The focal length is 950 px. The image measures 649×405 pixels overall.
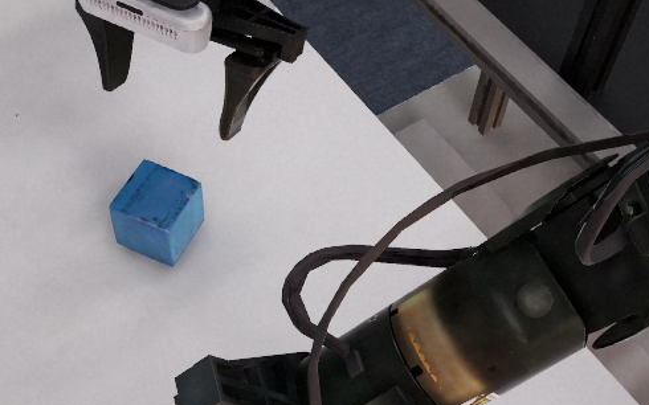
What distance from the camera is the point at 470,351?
0.375 m

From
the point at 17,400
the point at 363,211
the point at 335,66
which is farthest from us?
the point at 335,66

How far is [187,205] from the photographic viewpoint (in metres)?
0.697

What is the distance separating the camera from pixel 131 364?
67.7 cm

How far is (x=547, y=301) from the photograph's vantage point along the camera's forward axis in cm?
36.4

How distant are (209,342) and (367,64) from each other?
49.11 inches

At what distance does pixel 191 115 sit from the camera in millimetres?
807

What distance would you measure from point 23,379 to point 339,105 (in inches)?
13.38

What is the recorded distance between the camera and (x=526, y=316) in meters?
0.369

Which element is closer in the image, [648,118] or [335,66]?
[648,118]

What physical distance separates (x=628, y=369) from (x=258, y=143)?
0.468 m

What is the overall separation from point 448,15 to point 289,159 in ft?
0.611

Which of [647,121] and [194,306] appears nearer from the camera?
[194,306]

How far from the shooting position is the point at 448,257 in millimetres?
402

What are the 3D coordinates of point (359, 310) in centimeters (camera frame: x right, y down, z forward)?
(2.6, 8.0, 71.0)

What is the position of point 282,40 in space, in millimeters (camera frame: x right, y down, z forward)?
(-27, -103, 604)

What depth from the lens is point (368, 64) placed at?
1.868 meters

